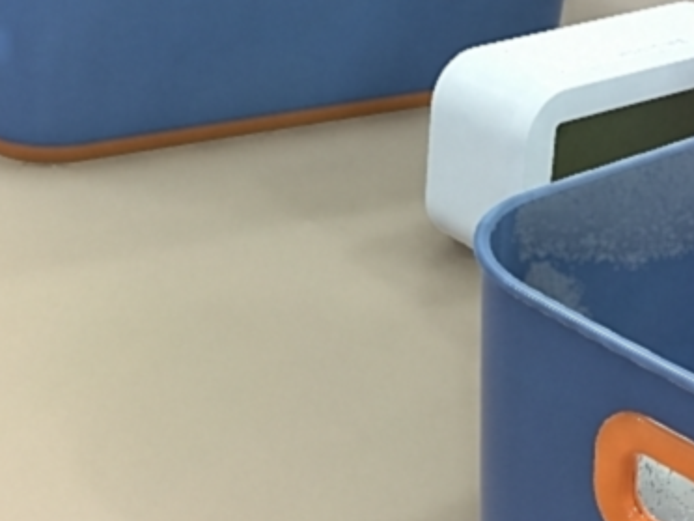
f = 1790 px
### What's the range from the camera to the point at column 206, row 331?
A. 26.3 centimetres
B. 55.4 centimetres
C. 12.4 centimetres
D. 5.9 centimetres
B.

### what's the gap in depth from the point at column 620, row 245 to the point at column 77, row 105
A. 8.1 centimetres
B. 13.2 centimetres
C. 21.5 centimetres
C.

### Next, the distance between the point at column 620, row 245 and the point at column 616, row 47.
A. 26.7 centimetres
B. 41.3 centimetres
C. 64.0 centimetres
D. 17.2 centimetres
D.

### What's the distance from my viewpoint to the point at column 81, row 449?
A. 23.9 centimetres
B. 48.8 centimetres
B.

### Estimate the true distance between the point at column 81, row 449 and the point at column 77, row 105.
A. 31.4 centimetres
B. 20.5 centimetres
B.

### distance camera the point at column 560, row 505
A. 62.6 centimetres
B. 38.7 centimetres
B.

